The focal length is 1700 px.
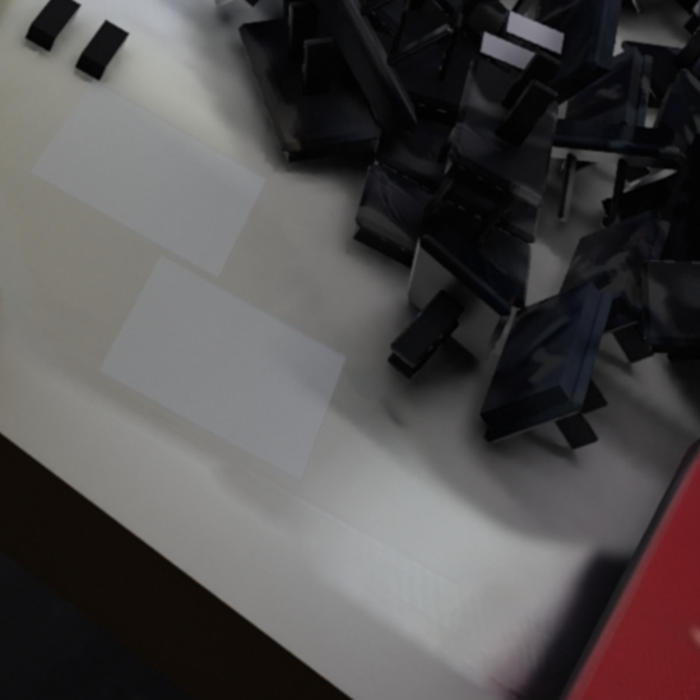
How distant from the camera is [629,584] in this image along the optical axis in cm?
32.8

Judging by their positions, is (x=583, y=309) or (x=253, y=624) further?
(x=583, y=309)

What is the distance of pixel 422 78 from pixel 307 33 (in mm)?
34

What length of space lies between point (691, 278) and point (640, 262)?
0.016 metres

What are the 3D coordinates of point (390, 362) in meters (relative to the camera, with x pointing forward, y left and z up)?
(0.347, -0.008, -0.003)

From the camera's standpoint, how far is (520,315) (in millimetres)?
370

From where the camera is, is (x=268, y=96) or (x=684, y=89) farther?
(x=684, y=89)

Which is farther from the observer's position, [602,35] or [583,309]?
[602,35]

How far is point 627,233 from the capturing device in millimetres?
391

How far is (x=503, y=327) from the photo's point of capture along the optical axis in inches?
13.08

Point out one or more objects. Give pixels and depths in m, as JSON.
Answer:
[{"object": "thin rectangular sheet", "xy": [193, 222], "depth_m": 0.346}]

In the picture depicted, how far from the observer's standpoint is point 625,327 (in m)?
0.368

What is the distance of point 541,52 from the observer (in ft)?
1.205

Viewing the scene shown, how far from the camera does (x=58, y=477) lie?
0.946ft

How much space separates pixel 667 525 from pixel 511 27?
132mm

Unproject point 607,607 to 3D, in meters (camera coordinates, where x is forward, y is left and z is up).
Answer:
(0.329, -0.050, -0.050)

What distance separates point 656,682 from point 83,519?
10.7 cm

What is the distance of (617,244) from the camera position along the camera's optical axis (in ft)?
1.277
